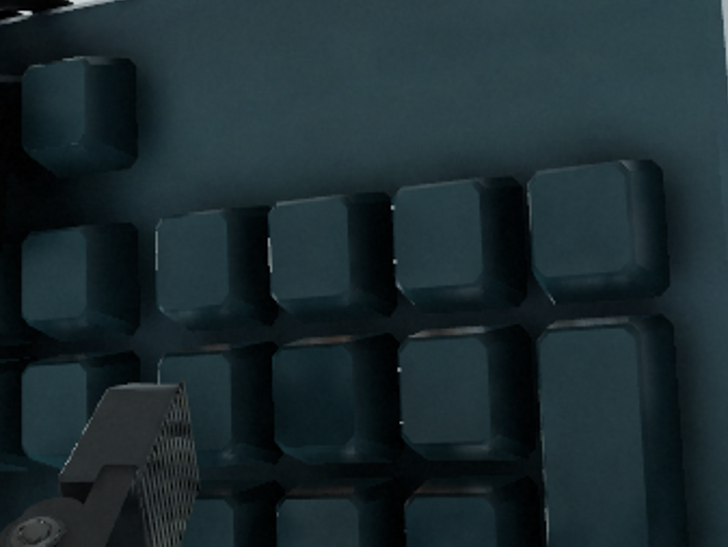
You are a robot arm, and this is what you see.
To touch the point at x=7, y=167, the robot must shift its gripper 7.2 centimeters to the left, 1.4 centimeters up and 4.1 centimeters forward.
Going by the hand-eye camera, the hand must shift toward the point at x=331, y=135 up.
The side offset from the fingertips to the point at x=249, y=468 works out to 3.4 centimeters to the left.
For the fingers to line up with the point at x=331, y=135, the hand should shift 2.3 centimeters to the left.
In the camera picture, the jaws need to travel toward the point at x=249, y=468 by going down.
The camera sees the point at x=331, y=135 at a depth of 16.7 centimeters.
